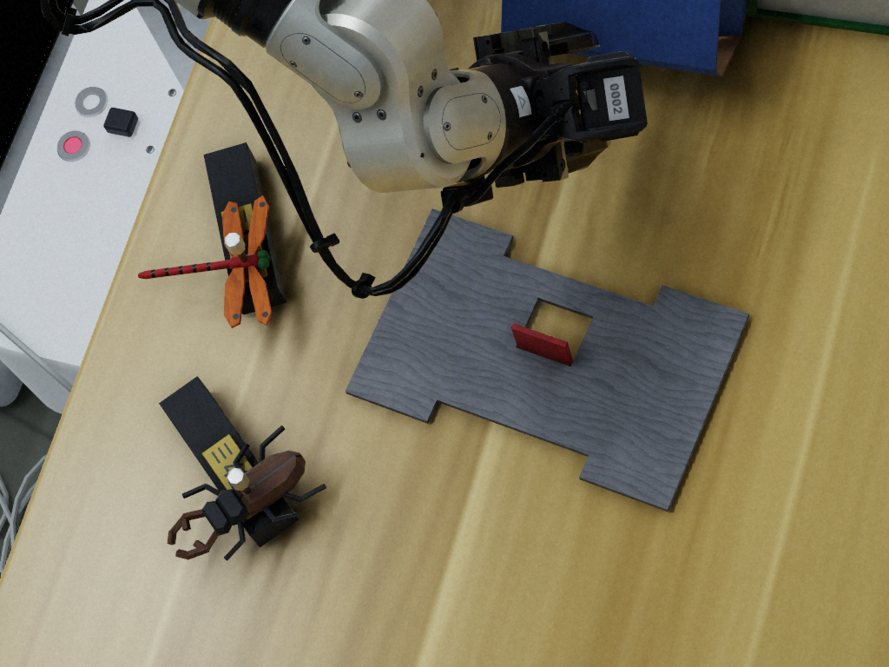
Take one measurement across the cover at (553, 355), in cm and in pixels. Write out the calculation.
True span ≈ 19.0 cm
Opposite edges: (390, 296), (709, 413)
Apparent span = √((709 - 390)² + (413 - 296)²) = 340 px
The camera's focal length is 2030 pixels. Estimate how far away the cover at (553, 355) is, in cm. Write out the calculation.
Depth = focal length × true span / apparent span = 2030 × 19.0 / 340 = 113.4 cm
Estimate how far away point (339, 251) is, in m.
1.16
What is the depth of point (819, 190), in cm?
112.4
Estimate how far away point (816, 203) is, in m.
1.12
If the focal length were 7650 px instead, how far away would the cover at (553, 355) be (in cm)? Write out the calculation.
Depth = focal length × true span / apparent span = 7650 × 19.0 / 340 = 427.5 cm
